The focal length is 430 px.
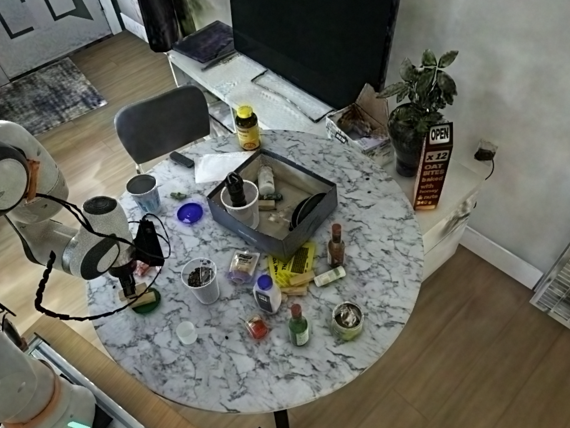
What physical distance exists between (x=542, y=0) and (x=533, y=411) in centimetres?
147.3

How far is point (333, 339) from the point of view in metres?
1.144

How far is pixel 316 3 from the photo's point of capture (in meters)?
1.686

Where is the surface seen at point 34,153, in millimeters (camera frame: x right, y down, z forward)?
(-386, -92, 670)

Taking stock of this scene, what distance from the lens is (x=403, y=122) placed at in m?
1.527

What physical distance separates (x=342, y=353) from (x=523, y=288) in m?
1.310

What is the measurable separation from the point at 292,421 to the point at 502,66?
5.063ft

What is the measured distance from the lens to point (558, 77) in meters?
1.398

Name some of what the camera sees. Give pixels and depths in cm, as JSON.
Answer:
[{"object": "open can", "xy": [350, 311], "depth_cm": 113.7}, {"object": "potted plant", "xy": [406, 129], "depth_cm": 147.7}, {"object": "chair", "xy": [160, 117], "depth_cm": 190.4}, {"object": "cup", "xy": [212, 294], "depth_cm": 120.3}, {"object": "green lid", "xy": [147, 307], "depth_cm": 124.3}]

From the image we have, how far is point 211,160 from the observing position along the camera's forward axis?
1.614 metres

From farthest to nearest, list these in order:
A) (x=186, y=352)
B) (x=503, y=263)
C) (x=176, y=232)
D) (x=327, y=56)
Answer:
(x=503, y=263) > (x=327, y=56) > (x=176, y=232) > (x=186, y=352)

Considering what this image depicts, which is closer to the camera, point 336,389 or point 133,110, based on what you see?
point 336,389

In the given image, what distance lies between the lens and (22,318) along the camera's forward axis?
6.897 feet

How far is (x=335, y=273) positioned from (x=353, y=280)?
6.1 centimetres

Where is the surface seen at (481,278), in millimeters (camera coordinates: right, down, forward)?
(938, 309, 2056)

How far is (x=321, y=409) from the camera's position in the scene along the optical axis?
1.737 m

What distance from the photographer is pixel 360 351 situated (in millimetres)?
1118

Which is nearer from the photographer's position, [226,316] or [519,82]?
[226,316]
